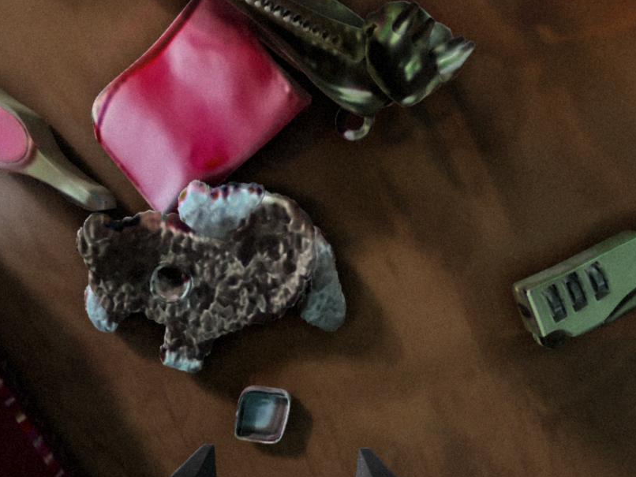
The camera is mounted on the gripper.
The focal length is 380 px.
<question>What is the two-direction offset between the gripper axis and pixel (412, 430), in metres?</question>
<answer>0.043 m to the right / 0.011 m down</answer>
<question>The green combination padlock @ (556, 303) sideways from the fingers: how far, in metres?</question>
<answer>0.075 m to the right</answer>
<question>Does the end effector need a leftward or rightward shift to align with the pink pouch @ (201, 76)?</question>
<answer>left</answer>
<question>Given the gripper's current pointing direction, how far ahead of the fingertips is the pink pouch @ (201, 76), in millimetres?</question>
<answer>26 mm</answer>
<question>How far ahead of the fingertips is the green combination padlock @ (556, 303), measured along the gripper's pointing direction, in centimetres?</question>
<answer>1.9 cm</answer>
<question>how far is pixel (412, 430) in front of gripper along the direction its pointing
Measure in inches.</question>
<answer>1.0 in</answer>
